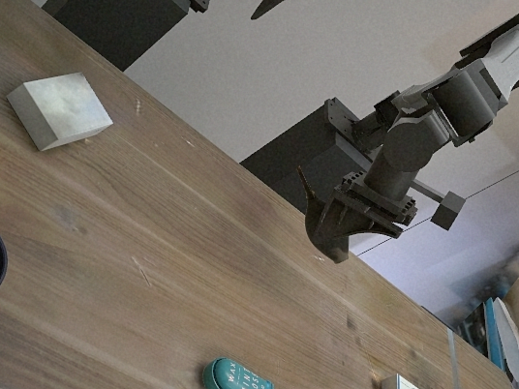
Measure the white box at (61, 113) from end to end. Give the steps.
Actual size ≈ 7.5 cm
Opposite edges: (40, 79), (77, 140)
Size in the image = sqrt((77 - 40)^2 + (140 - 79)^2) = 71 px
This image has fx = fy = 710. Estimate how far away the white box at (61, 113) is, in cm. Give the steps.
Depth = focal length * actual size / size in the image = 710 * 7.5 / 71 = 75.0 cm
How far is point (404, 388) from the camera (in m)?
1.05
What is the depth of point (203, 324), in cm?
83.5
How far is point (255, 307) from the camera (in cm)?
92.1
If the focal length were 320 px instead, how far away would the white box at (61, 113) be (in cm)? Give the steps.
Depth = focal length * actual size / size in the image = 320 * 7.5 / 71 = 33.8 cm
